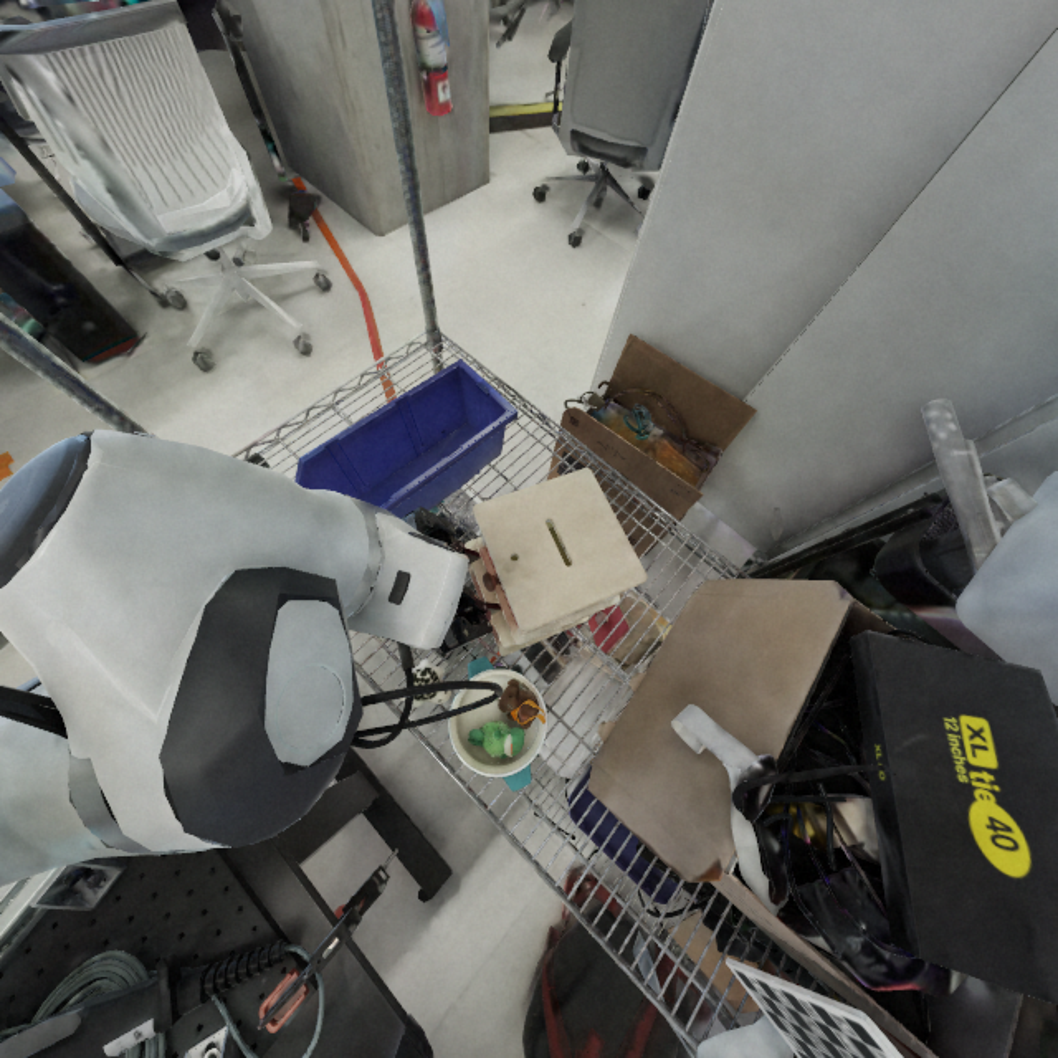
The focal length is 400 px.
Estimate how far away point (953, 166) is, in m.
0.644
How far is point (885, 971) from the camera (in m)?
0.335
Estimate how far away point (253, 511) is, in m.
0.185
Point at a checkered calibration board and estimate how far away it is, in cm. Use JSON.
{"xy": [799, 1007], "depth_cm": 38.8}
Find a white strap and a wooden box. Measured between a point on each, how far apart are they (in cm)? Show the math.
White strap: pixel (746, 772), depth ≈ 37.1 cm
Wooden box: pixel (576, 569), depth ≈ 43.3 cm
Difference across the image ≈ 23.4 cm
Depth difference = 43.3 - 37.1 = 6.2 cm
Straight-line distance = sqrt(difference across the image^2 + depth difference^2) = sqrt(23.4^2 + 6.2^2) = 24.2 cm
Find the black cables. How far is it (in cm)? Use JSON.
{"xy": [791, 812], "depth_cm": 36.9}
